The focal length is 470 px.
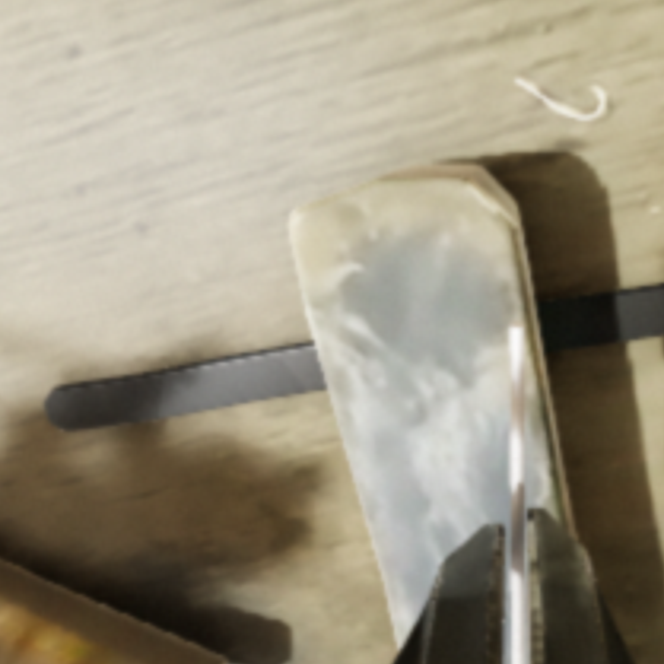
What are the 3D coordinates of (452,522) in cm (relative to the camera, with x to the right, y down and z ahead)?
(3.3, 4.4, 12.8)

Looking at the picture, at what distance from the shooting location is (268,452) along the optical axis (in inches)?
7.56

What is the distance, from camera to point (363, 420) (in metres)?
0.125

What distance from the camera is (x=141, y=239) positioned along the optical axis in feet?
0.575

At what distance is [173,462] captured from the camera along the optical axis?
8.12 inches

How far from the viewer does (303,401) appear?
179 millimetres

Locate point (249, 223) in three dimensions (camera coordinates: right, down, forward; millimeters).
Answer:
(-21, -35, 160)

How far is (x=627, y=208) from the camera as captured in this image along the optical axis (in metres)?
0.113

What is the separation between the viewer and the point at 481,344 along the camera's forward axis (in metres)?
0.106

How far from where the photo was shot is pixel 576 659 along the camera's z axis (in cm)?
5.2

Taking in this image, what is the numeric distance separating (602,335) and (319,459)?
10.2cm

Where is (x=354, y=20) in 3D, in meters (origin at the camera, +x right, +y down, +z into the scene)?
(0.005, -0.086, 0.122)

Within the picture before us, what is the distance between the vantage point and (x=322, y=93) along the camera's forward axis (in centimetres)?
13.4
